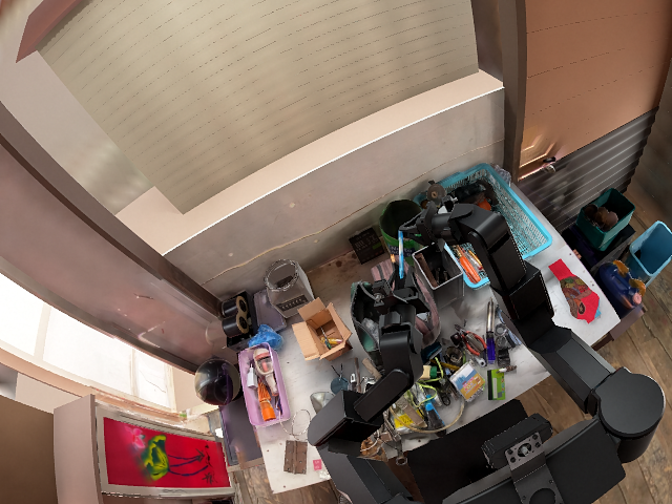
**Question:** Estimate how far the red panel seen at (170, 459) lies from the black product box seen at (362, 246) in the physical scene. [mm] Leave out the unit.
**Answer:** 1435

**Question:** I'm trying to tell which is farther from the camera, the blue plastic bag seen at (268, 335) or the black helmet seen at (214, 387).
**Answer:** black helmet

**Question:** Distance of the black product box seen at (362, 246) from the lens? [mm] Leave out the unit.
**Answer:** 1096

